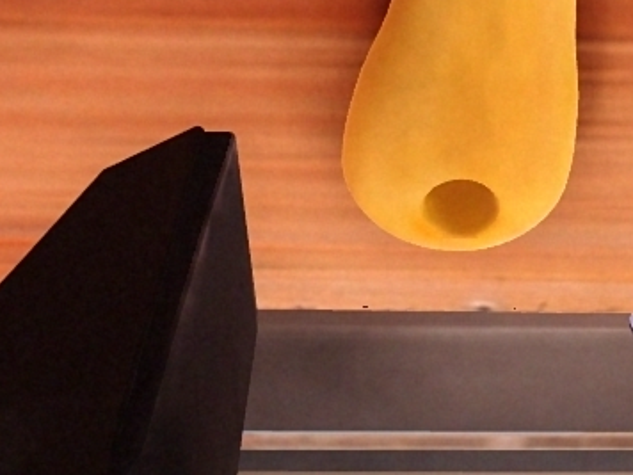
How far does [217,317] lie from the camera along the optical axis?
0.239 ft

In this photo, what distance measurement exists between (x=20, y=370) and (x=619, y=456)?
44.1 centimetres

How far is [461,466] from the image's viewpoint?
0.467 m

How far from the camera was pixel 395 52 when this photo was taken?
3.85 inches

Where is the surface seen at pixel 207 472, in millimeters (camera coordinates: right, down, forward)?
(-8, 17, 69)

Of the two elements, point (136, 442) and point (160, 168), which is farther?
point (160, 168)

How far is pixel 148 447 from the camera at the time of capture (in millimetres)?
54

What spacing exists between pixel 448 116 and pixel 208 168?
0.034 meters

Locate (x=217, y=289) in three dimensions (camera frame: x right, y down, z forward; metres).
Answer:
(-0.007, 0.004, 0.073)

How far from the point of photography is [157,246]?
66 millimetres

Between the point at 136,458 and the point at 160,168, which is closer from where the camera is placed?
the point at 136,458

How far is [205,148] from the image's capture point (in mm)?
76

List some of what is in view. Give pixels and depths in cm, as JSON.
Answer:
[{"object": "toy knife", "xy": [441, 73], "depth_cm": 9.6}]

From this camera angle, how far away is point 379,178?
0.343 ft

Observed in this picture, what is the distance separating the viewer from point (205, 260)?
0.068 metres

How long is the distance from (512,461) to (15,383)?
433 mm
